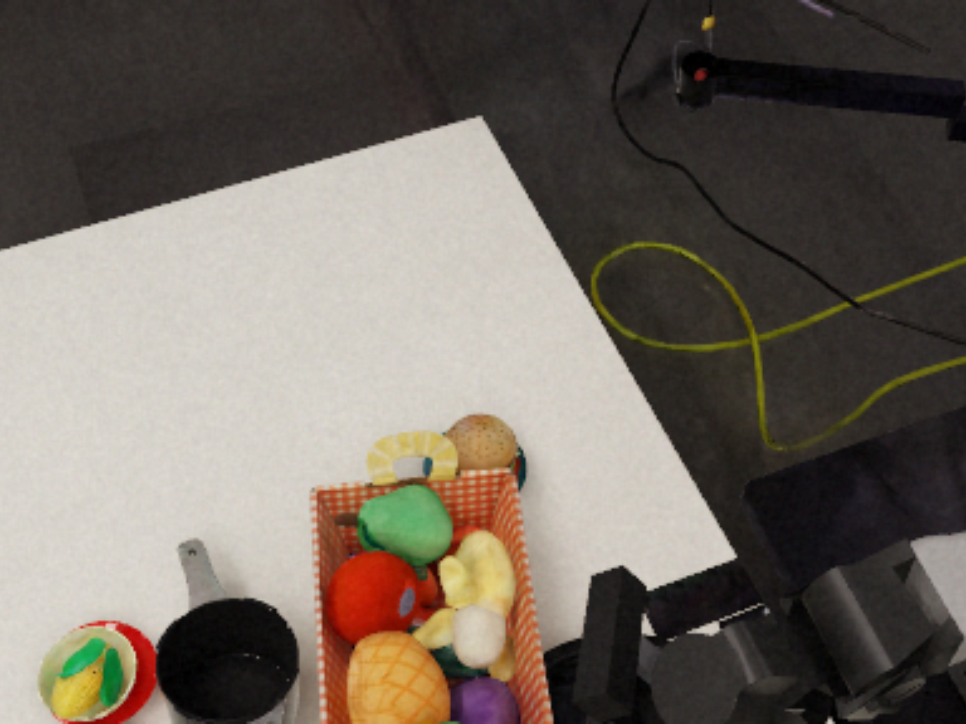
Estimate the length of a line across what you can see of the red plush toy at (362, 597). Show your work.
True size ≈ 8.2 cm
Endpoints: (324, 608), (419, 583)
Size in pixels = √((419 − 324)² + (608 − 583)²) = 98 px
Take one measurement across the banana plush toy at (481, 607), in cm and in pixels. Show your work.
True size ≈ 10.3 cm
Endpoints: (461, 660), (505, 545)
Size in pixels = √((505 − 461)² + (660 − 545)²) = 123 px
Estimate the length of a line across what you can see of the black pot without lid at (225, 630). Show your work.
True size ≈ 10.1 cm
Endpoints: (166, 630), (291, 630)
Size in pixels = 291 − 166 = 125 px
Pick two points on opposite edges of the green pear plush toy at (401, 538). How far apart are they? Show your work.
True size ≈ 7.0 cm
Endpoints: (380, 495), (415, 565)
Size in pixels = √((415 − 380)² + (565 − 495)²) = 78 px
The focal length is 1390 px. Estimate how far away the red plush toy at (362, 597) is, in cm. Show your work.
Distance = focal length × true size ÷ size in pixels = 1390 × 8.2 ÷ 98 = 116.3 cm
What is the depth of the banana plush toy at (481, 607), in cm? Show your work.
Distance = focal length × true size ÷ size in pixels = 1390 × 10.3 ÷ 123 = 116.4 cm
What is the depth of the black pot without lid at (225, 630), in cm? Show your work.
Distance = focal length × true size ÷ size in pixels = 1390 × 10.1 ÷ 125 = 112.3 cm
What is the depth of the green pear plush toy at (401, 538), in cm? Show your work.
Distance = focal length × true size ÷ size in pixels = 1390 × 7.0 ÷ 78 = 124.7 cm
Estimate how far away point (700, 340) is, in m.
2.392
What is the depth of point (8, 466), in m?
1.312
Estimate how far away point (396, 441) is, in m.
1.218
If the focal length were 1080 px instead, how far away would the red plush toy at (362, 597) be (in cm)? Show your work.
Distance = focal length × true size ÷ size in pixels = 1080 × 8.2 ÷ 98 = 90.4 cm
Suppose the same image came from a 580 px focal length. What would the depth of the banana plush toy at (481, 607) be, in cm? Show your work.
Distance = focal length × true size ÷ size in pixels = 580 × 10.3 ÷ 123 = 48.6 cm
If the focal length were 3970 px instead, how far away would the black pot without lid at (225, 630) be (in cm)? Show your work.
Distance = focal length × true size ÷ size in pixels = 3970 × 10.1 ÷ 125 = 320.8 cm
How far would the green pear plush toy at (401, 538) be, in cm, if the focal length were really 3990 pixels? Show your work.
Distance = focal length × true size ÷ size in pixels = 3990 × 7.0 ÷ 78 = 358.1 cm
